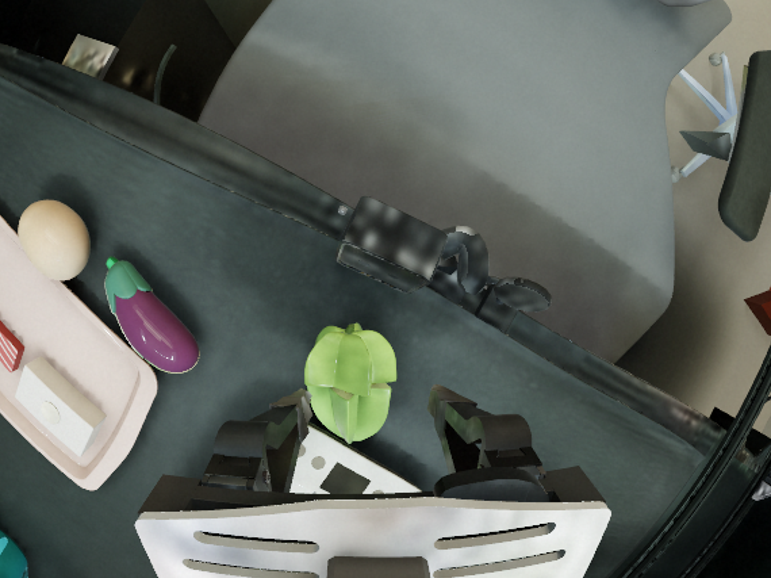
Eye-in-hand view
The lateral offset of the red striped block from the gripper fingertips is 27.9 cm left.
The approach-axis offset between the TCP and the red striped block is 1.2 cm.
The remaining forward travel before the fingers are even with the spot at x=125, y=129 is 3.3 cm.
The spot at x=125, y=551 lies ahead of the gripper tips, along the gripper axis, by 2.8 cm.
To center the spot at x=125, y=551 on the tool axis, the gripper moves 22.8 cm left and 19.5 cm down.
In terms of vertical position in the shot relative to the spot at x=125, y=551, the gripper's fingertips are further up.
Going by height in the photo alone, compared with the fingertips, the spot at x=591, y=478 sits lower.
